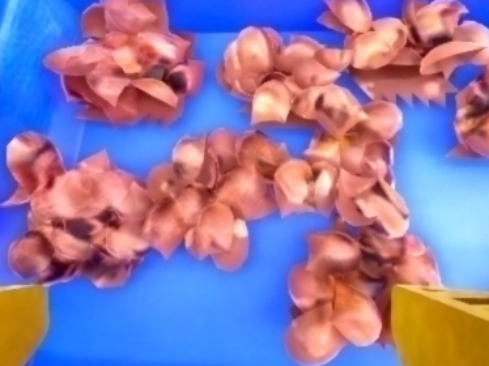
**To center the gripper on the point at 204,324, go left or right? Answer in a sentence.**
Measured against the claw, the point at 204,324 lies left.

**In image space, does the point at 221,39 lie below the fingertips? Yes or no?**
No.

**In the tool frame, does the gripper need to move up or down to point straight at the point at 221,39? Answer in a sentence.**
To aim directly at the point at 221,39, the end effector must shift, in its own frame, up.

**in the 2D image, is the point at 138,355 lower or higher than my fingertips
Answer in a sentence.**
The point at 138,355 is lower in the 2D image.

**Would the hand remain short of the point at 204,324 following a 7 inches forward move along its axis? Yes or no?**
no

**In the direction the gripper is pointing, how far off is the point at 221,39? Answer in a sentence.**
Measured along the approach axis, the fingertips are short of the point at 221,39 by 168 millimetres.

